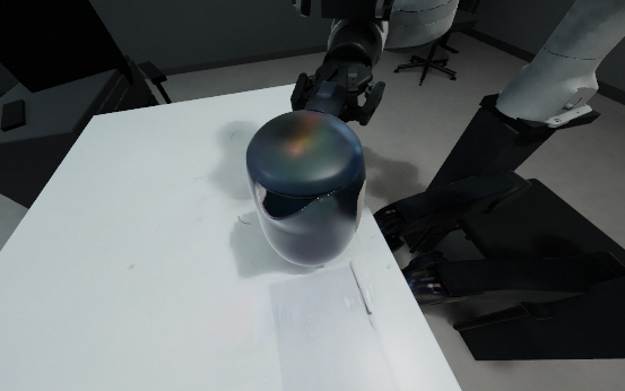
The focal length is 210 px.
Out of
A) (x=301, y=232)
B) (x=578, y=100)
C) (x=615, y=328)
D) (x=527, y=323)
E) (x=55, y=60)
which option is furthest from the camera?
(x=55, y=60)

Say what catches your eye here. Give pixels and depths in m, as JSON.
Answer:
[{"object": "kettle", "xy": [321, 163], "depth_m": 0.189}]

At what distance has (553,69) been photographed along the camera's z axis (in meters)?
0.55

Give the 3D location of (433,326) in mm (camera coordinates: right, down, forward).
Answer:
(536, 601, 972)

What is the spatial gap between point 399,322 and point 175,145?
27.31 inches

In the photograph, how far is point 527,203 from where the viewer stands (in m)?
0.84

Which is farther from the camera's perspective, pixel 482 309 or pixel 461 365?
pixel 482 309

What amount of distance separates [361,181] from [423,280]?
0.48 m

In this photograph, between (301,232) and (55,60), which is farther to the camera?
(55,60)

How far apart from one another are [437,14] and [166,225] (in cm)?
60.1

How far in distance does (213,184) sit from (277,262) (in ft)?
0.87

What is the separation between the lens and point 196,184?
502 millimetres

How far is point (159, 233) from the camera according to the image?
41.5 centimetres

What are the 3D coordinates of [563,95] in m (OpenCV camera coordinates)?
(0.585, -0.230, 0.568)

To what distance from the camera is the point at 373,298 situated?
34.3 cm

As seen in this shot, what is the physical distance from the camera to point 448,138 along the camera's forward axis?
1853 millimetres

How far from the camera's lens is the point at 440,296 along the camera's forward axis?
54.2 cm

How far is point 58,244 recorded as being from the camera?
39.4 cm
